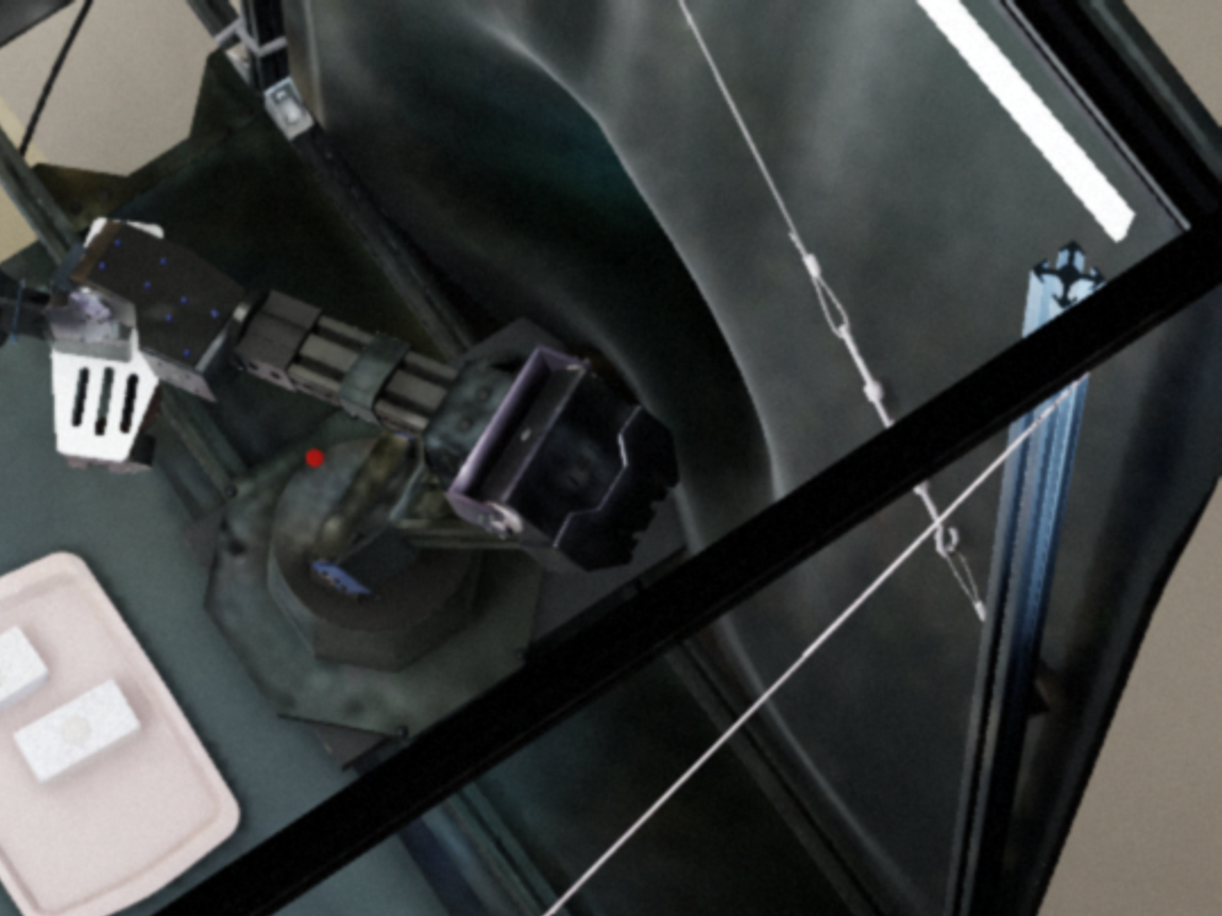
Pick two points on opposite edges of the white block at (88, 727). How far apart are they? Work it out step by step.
True size ≈ 7.2 cm
Edge pixels: (27, 763), (129, 705)
Apparent size = sqrt((129 - 27)^2 + (763 - 705)^2) = 117 px
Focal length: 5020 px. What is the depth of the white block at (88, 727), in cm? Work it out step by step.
Distance from the camera = focal length * true size / apparent size = 5020 * 7.2 / 117 = 308.9 cm
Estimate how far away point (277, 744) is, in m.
3.135
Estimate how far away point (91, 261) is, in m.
2.855
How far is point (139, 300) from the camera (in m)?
2.829
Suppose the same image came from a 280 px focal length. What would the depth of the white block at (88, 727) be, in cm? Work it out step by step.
Distance from the camera = focal length * true size / apparent size = 280 * 7.2 / 117 = 17.2 cm
